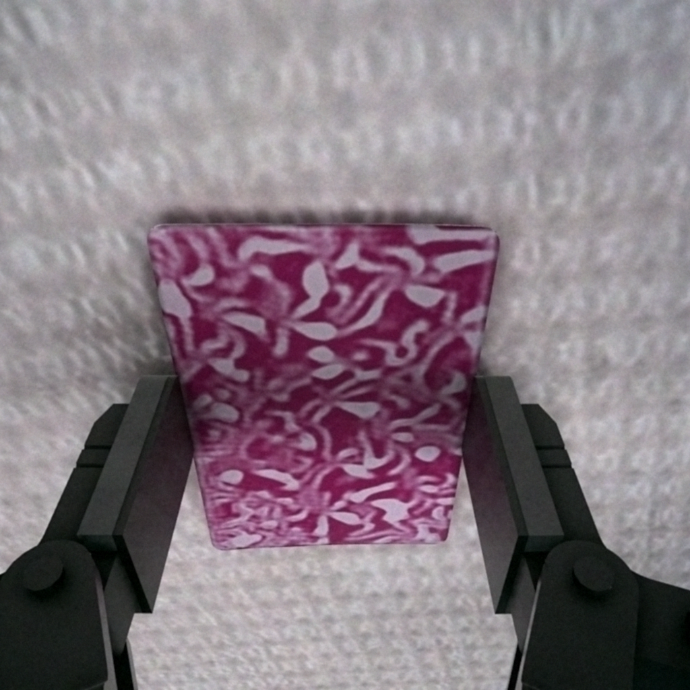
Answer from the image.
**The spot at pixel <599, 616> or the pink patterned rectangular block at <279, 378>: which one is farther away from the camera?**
The pink patterned rectangular block at <279, 378>.

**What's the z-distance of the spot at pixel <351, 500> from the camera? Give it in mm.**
Approx. 142 mm.

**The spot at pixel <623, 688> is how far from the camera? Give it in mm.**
Approx. 72 mm.

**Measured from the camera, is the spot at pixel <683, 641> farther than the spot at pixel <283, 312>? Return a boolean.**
False

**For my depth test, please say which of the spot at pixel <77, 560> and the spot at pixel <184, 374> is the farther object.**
The spot at pixel <184, 374>.

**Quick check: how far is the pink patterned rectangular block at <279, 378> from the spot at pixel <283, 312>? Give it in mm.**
Approx. 16 mm.

